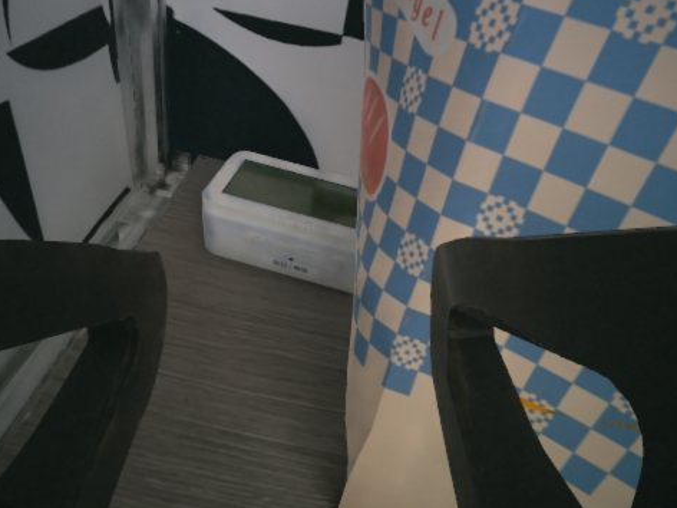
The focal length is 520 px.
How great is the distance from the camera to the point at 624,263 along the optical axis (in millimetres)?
32

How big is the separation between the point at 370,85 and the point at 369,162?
0.094 ft

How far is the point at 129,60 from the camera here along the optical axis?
0.412 m

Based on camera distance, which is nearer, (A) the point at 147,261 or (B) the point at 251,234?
(A) the point at 147,261

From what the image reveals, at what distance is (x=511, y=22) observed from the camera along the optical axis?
133 mm

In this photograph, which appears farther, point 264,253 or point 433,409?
point 264,253

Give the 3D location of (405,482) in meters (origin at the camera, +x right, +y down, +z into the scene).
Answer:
(0.027, 0.093, 0.209)

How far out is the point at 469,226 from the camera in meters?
0.156

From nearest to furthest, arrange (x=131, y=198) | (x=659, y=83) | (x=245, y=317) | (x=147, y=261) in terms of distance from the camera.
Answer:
(x=147, y=261), (x=659, y=83), (x=245, y=317), (x=131, y=198)

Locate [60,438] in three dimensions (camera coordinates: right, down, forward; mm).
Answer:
(-36, 24, 67)

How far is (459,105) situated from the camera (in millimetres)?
147

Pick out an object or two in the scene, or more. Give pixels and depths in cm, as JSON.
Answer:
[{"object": "white digital clock", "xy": [238, 200], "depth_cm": 33.8}]

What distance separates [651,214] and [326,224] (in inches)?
8.81

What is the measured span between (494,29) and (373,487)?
17.8cm

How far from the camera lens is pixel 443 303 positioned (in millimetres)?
81

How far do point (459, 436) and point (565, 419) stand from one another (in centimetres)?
11.9

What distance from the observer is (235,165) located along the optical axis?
0.369 m

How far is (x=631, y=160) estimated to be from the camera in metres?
0.126
